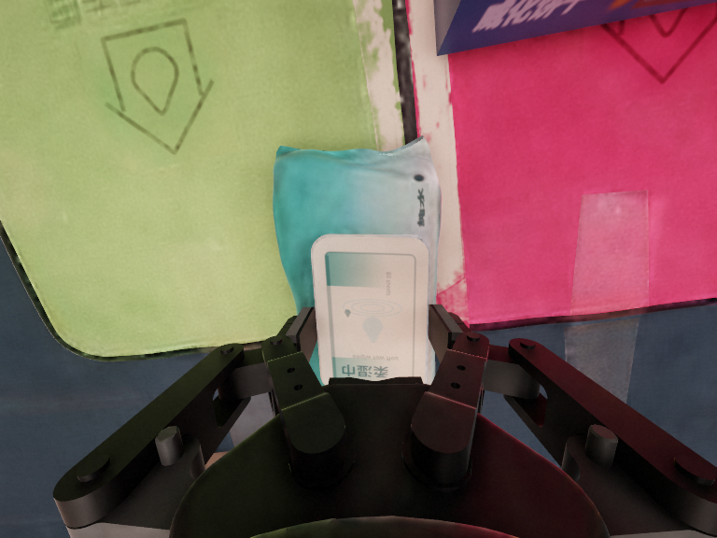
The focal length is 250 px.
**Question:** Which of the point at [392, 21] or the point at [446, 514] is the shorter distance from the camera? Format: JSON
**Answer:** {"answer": "point at [446, 514]"}

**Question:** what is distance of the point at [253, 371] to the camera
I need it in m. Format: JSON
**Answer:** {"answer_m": 0.100}

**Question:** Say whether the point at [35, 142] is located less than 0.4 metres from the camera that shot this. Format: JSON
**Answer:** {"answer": true}

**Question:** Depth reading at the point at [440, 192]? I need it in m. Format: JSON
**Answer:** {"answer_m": 0.142}

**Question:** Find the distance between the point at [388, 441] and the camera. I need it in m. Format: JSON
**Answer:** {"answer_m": 0.060}

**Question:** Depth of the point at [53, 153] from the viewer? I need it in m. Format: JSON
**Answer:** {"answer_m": 0.168}

